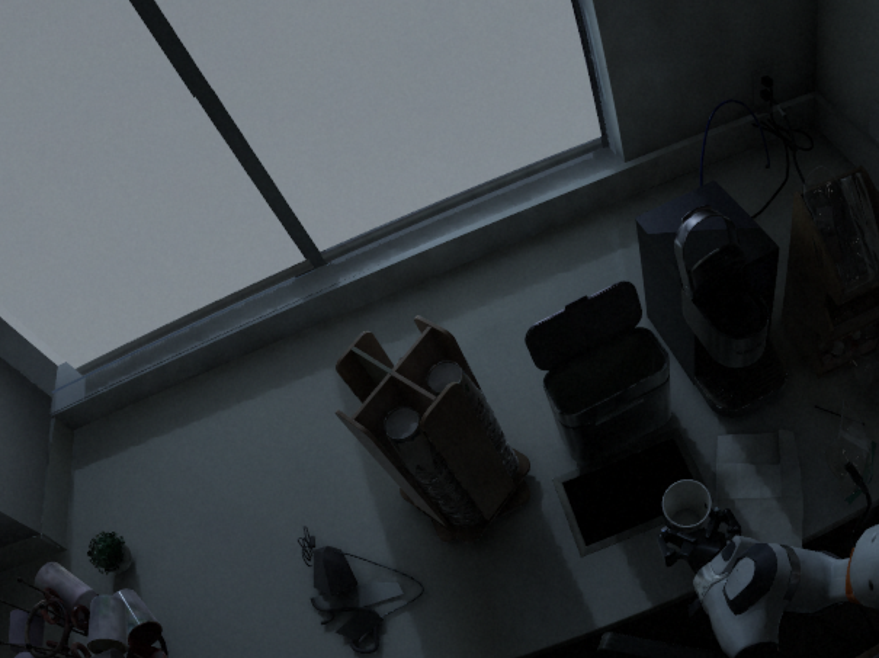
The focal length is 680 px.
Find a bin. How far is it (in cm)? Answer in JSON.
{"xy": [612, 400], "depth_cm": 122.3}
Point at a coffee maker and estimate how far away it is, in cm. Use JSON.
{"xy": [705, 234], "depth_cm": 121.7}
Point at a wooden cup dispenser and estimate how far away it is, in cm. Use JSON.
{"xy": [400, 384], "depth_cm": 111.9}
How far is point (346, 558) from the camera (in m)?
1.46
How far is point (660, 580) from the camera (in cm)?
119.3
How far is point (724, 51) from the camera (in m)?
1.49
